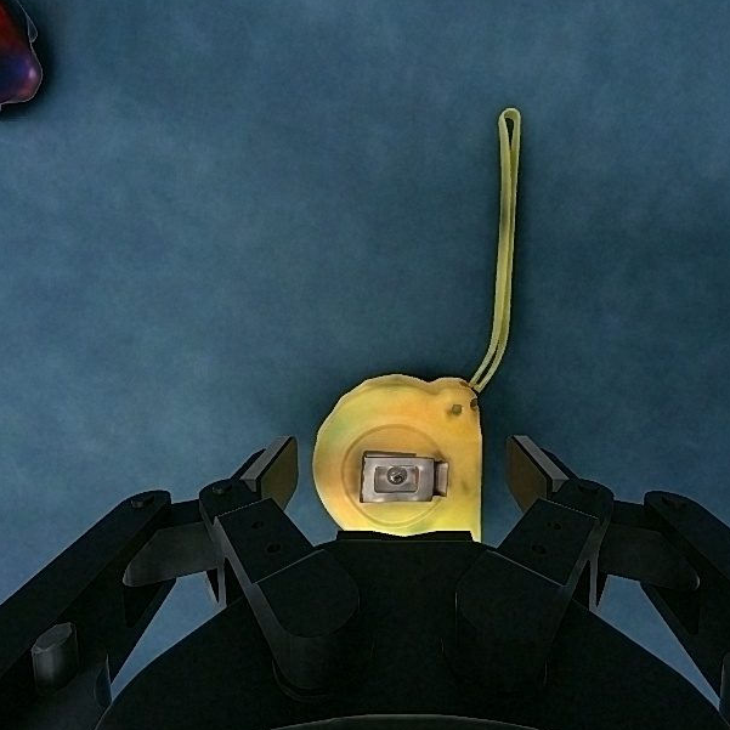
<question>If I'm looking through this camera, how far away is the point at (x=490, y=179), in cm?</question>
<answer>Approximately 14.0 cm.</answer>
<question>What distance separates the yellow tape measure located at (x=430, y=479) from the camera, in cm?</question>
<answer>About 12.8 cm.</answer>
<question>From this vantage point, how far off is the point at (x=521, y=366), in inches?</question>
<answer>The point at (x=521, y=366) sits about 6.1 in away.</answer>
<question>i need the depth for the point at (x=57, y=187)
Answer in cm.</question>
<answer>Estimated at 15.9 cm.</answer>
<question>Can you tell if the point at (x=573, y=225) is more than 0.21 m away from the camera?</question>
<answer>No</answer>
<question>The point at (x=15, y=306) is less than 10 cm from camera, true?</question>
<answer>No</answer>
